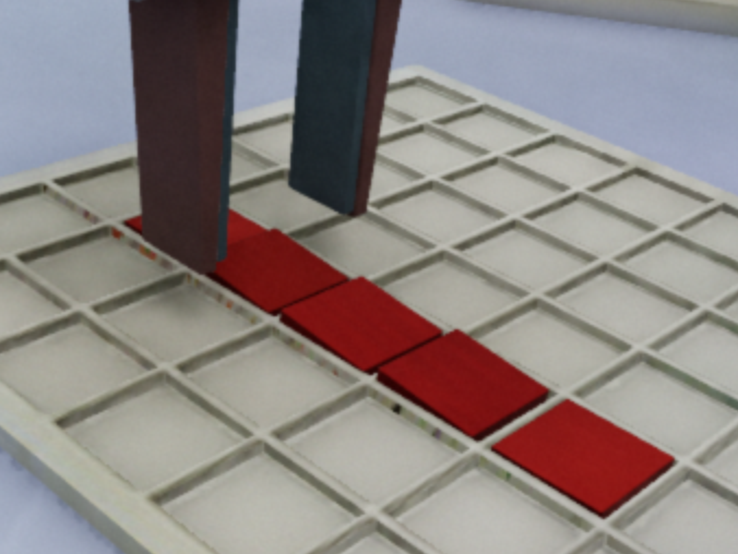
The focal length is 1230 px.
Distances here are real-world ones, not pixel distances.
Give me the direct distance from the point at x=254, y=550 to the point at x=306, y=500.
I'd say 17 millimeters.
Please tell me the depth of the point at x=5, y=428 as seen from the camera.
226 millimeters.
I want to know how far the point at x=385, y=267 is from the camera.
I'd say 301 millimeters.
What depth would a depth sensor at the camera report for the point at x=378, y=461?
233 millimeters from the camera.
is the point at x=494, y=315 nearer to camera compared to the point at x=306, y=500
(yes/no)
No
